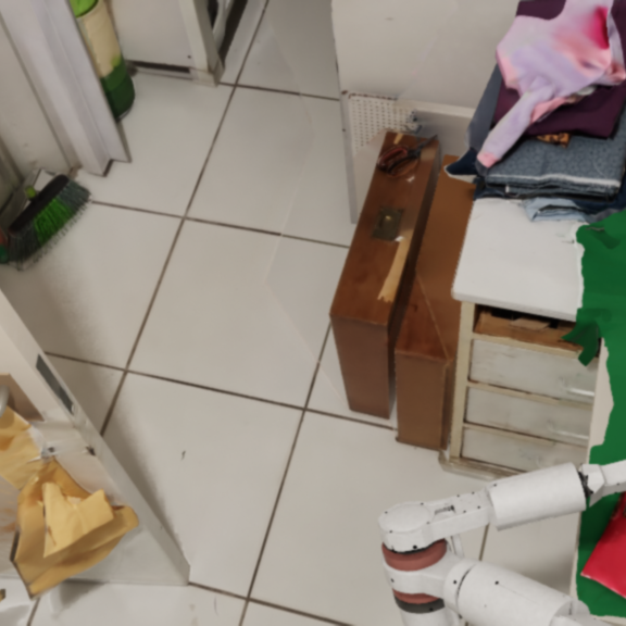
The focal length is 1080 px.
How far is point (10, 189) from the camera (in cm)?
291.0
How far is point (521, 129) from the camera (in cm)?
164.3
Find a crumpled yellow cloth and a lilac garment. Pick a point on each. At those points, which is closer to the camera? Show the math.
Crumpled yellow cloth: pixel (84, 523), depth ≈ 175.0 cm
Lilac garment: pixel (580, 48), depth ≈ 157.8 cm
Depths: 157.8 < 175.0
Answer: lilac garment
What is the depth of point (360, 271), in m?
2.140
